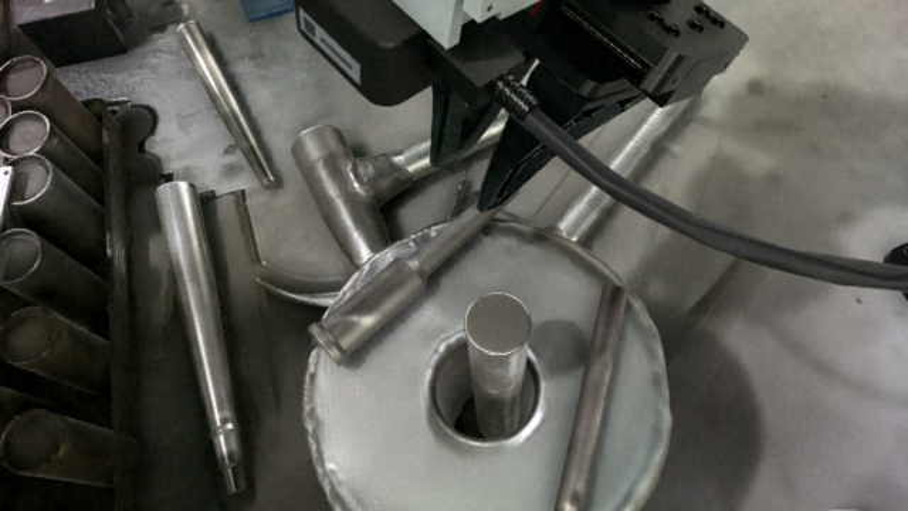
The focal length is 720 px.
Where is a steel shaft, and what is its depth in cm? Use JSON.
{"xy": [253, 149], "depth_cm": 56.9}
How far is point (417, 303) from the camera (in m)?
0.319
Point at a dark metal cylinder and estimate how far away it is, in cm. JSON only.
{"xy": [37, 335], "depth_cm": 43.9}
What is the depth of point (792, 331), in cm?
50.5
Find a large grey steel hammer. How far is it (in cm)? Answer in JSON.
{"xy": [348, 220], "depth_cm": 51.1}
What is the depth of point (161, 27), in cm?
64.3
